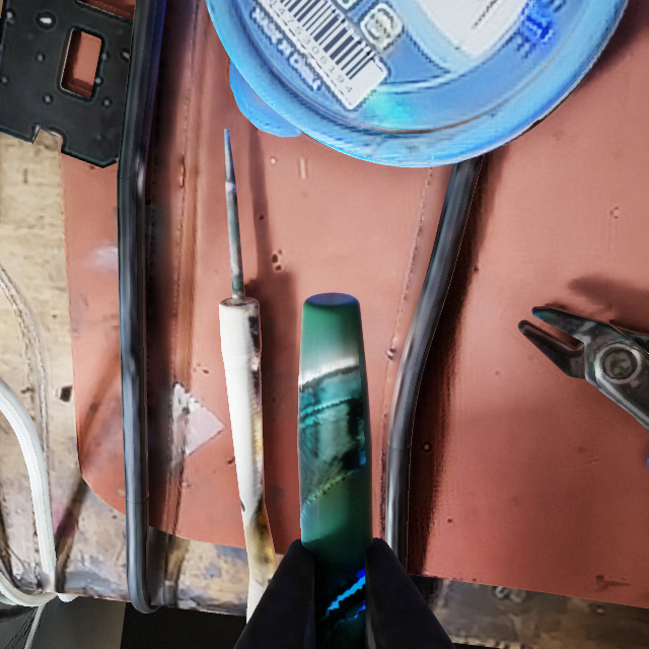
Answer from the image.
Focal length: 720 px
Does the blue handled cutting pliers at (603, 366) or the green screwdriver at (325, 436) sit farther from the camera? blue handled cutting pliers
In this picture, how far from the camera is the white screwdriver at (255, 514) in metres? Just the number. 0.159
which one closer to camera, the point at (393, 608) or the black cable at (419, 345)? point at (393, 608)
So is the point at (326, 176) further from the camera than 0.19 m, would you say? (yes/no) no
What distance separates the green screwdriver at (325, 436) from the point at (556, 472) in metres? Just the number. 0.083
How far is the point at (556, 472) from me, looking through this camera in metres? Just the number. 0.156
